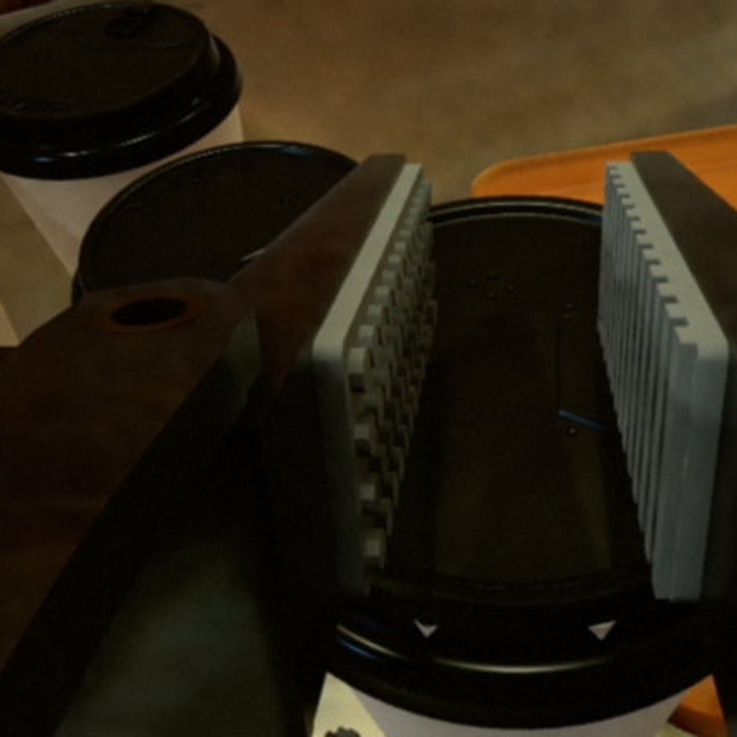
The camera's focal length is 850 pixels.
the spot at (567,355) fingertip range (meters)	0.02
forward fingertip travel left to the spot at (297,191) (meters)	0.12
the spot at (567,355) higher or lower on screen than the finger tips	lower
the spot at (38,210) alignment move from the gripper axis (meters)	0.16 to the left and 0.04 down
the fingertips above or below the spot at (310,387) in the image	above
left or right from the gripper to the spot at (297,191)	left
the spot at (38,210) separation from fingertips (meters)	0.24
